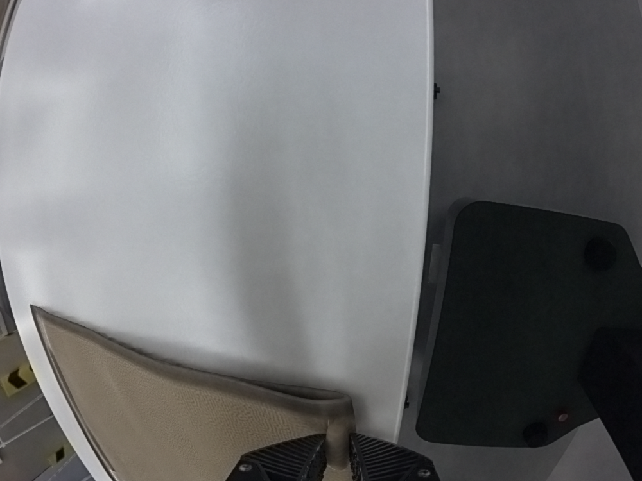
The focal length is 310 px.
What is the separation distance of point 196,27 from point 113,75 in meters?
0.07

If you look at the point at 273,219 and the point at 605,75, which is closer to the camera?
the point at 273,219

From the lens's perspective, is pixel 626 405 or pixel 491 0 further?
pixel 491 0

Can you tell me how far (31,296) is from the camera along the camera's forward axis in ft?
0.84

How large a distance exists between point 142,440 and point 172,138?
259 mm

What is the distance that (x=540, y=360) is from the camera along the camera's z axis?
0.50 meters

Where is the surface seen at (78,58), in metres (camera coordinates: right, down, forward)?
(-0.194, -0.144, 0.160)

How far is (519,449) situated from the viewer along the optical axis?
0.86 metres

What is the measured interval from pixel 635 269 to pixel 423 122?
692mm

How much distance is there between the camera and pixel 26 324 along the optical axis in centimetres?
29.5

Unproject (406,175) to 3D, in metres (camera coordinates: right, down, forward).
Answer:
(0.030, -0.024, 0.107)

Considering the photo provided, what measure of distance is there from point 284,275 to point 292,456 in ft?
0.25

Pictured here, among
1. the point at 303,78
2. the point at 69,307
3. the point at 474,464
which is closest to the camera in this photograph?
the point at 303,78

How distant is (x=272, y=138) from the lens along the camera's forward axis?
0.12 m

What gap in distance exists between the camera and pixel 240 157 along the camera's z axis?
0.13m

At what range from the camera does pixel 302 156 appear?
0.12m

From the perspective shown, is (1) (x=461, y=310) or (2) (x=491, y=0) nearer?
(1) (x=461, y=310)

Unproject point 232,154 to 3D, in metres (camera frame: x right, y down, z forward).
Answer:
(-0.039, -0.038, 0.128)

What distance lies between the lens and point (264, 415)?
0.465 feet

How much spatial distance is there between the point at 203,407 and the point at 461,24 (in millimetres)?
1038

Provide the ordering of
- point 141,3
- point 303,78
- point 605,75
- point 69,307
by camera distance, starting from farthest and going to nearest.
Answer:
point 605,75 → point 69,307 → point 141,3 → point 303,78

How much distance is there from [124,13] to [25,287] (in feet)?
1.12

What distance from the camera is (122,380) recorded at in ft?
0.62
